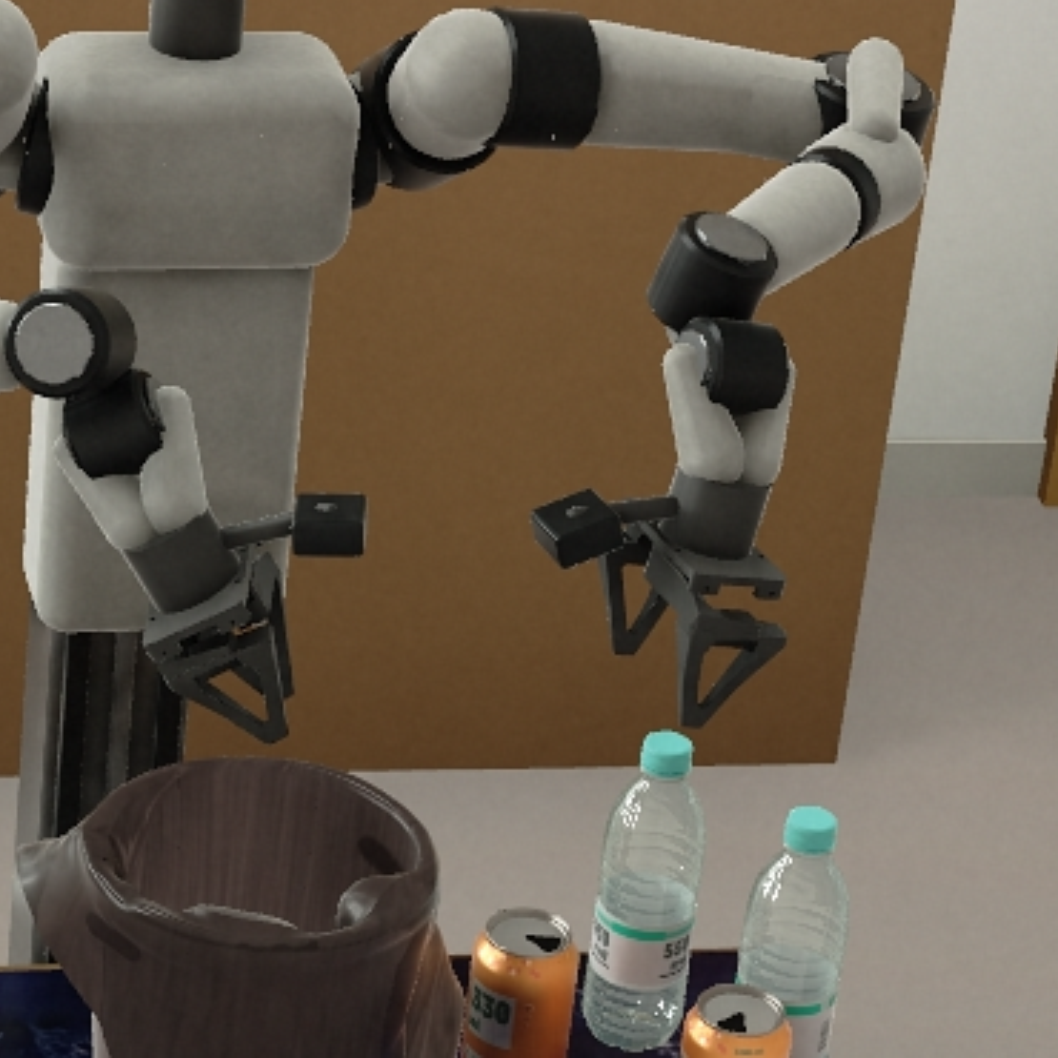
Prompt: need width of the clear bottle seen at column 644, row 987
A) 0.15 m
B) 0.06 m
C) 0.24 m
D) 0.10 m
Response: B

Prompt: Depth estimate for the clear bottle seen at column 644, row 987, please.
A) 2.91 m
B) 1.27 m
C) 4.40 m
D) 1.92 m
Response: A

